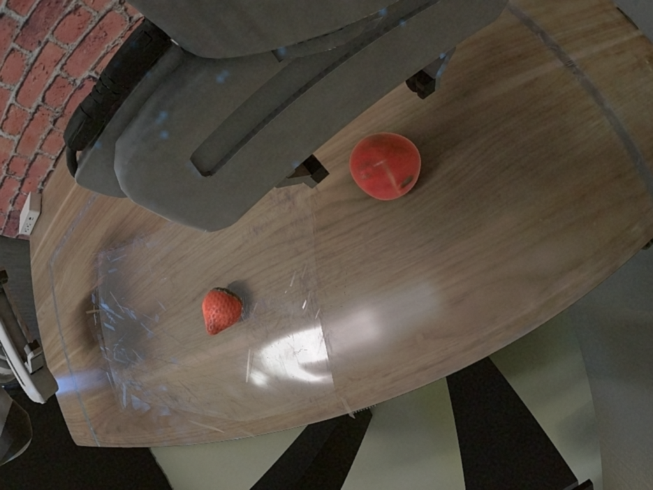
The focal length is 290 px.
The camera's distance to the clear plastic wrap near (x=166, y=316) comes out to 33.7 cm.
The picture puts the white box near (x=30, y=217) at a depth of 54.5 cm.
From the camera's viewpoint, the farther of the spot at (x=629, y=124) and the spot at (x=565, y=311) is the spot at (x=565, y=311).
